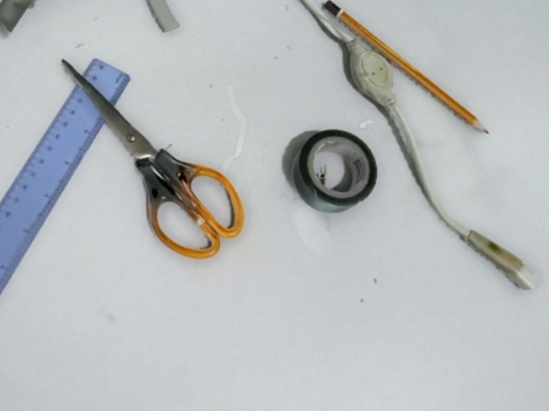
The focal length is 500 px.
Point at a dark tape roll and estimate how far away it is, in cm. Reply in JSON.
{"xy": [336, 139], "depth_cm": 35.9}
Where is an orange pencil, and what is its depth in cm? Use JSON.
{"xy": [400, 64], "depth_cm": 40.7}
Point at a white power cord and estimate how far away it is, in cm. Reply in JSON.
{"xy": [372, 82], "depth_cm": 38.4}
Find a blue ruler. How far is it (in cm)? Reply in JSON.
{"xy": [1, 234], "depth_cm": 31.6}
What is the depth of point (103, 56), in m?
0.368
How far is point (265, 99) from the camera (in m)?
0.381
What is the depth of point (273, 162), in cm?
36.7
